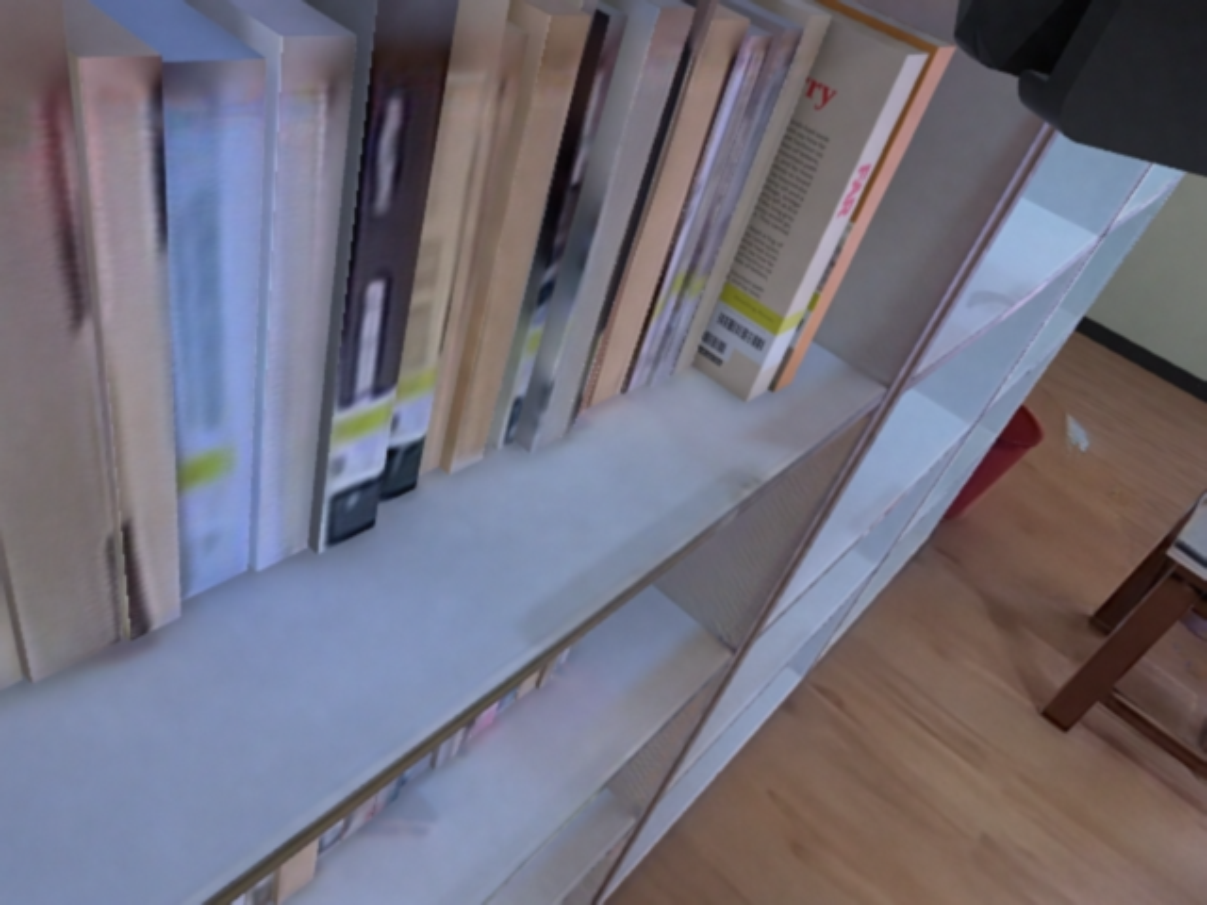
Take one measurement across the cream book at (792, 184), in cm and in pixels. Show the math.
Real span ≈ 20.9 cm
Endpoints: (706, 374), (866, 24)
Span in the image = sqrt((866 - 706)^2 + (374 - 24)^2) = 385 px
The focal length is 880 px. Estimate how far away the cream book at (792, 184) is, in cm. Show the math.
Distance from the camera = focal length * real span / span in the image = 880 * 20.9 / 385 = 47.8 cm
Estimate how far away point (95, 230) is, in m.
0.213
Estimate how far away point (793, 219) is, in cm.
47.9
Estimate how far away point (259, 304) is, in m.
0.275
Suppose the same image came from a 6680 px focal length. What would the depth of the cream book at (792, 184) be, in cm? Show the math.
Distance from the camera = focal length * real span / span in the image = 6680 * 20.9 / 385 = 362.6 cm
